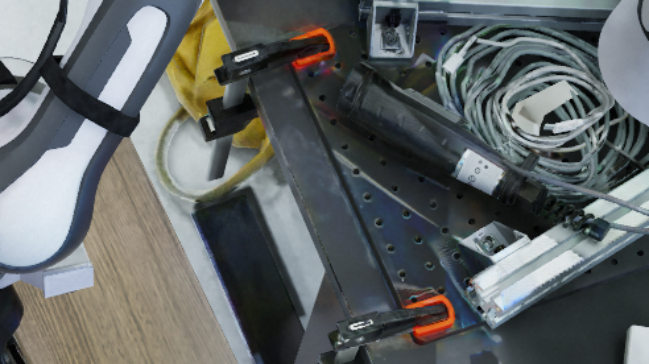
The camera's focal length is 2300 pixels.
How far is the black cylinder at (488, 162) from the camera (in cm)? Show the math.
Real size ~ 25.3 cm
Opposite edges: (343, 86), (609, 226)
Size in pixels = sqrt((609 - 343)**2 + (226 - 86)**2) = 301 px
Distance from the camera = focal length * real size / size in pixels = 2300 * 25.3 / 301 = 193.3 cm
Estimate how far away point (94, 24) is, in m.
1.513
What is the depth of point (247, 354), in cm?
267.5
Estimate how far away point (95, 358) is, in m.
1.912
